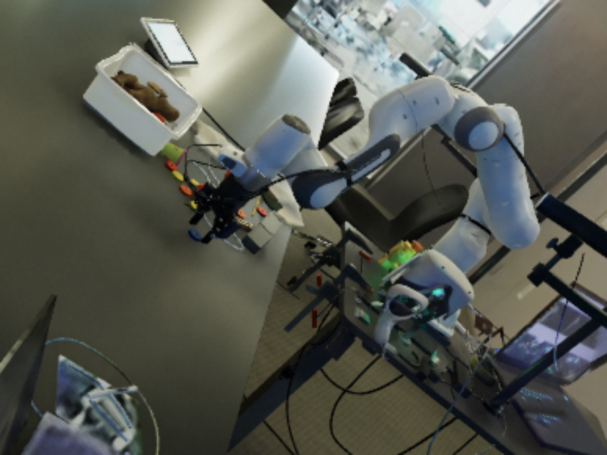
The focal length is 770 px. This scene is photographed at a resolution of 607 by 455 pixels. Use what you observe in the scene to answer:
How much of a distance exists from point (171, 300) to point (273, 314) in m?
2.02

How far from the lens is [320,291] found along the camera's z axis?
2.00 m

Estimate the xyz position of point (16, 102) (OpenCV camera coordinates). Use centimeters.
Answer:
(-63.0, -27.4, 166.5)

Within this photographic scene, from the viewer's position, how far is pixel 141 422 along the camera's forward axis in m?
1.20

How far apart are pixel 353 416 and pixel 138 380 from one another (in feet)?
7.29

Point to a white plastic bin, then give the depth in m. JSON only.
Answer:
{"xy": [104, 101], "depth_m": 1.881}

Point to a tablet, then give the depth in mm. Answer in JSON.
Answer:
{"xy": [170, 49], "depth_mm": 2551}

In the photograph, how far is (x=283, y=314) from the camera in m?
3.60

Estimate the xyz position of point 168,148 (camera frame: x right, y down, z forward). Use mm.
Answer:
(-350, -205, 1996)

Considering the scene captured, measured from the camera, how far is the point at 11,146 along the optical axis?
1.52m

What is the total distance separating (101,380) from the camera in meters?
1.20

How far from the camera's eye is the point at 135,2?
2867 mm

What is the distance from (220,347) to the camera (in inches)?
60.21

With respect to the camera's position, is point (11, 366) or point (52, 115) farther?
point (52, 115)

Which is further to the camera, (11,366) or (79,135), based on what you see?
(79,135)

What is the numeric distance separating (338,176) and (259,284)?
14.03 inches

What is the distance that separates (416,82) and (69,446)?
110.7 cm

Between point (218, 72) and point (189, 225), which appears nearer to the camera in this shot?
point (189, 225)

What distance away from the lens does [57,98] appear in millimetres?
1825
